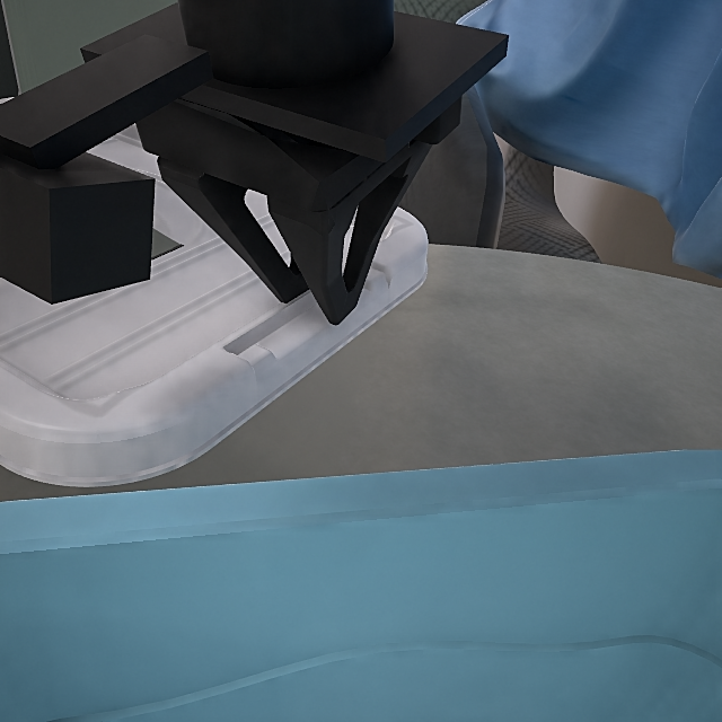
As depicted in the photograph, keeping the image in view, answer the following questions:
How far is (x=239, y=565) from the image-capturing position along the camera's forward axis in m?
0.122

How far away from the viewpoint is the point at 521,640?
0.155m

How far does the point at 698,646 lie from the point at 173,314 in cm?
20.0

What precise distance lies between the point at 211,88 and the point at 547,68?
2.400ft

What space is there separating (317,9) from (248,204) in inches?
7.79

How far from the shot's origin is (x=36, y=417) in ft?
0.611

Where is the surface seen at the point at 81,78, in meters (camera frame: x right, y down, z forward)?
(-0.059, -0.060, 0.139)

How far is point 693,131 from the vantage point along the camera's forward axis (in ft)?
2.323

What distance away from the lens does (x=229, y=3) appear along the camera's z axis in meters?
0.152

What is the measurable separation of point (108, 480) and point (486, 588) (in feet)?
0.376

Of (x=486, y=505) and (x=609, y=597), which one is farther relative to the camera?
(x=609, y=597)

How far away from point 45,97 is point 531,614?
6.01 inches

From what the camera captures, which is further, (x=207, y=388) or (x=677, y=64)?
(x=677, y=64)

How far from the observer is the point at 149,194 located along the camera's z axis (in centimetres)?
13.3

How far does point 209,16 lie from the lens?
0.157 m

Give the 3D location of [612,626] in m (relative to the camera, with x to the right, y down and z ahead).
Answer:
(0.061, 0.065, 0.160)

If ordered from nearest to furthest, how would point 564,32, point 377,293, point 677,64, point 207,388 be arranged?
1. point 207,388
2. point 377,293
3. point 677,64
4. point 564,32

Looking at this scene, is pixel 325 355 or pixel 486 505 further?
pixel 325 355

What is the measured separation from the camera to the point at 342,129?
151mm

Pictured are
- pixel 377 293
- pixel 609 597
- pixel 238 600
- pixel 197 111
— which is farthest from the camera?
pixel 377 293

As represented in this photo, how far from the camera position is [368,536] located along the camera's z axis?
125mm

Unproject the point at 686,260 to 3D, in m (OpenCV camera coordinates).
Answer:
(0.344, -0.107, 0.694)
